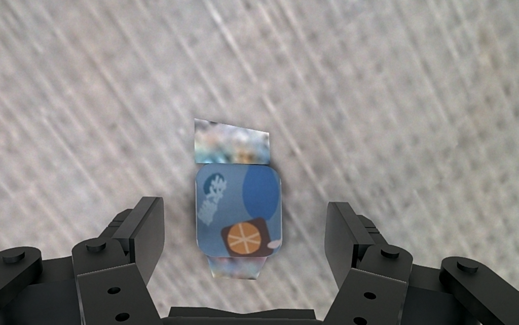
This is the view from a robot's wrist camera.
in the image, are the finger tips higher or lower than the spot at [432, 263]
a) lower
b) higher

b) higher

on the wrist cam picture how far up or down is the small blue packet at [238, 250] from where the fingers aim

Down 0.017 m

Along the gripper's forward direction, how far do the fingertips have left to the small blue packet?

0.011 m

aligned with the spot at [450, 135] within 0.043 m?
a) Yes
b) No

b) No

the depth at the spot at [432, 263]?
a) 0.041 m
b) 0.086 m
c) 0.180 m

c) 0.180 m

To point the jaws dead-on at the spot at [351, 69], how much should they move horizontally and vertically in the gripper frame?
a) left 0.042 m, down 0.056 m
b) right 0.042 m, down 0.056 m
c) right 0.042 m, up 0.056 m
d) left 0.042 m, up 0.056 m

c) right 0.042 m, up 0.056 m

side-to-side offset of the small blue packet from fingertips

Left 0.003 m

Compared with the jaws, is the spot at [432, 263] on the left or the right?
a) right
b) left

a) right

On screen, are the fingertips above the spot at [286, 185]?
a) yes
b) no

b) no

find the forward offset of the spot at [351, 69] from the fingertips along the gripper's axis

0.020 m

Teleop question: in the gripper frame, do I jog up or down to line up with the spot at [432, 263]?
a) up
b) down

b) down

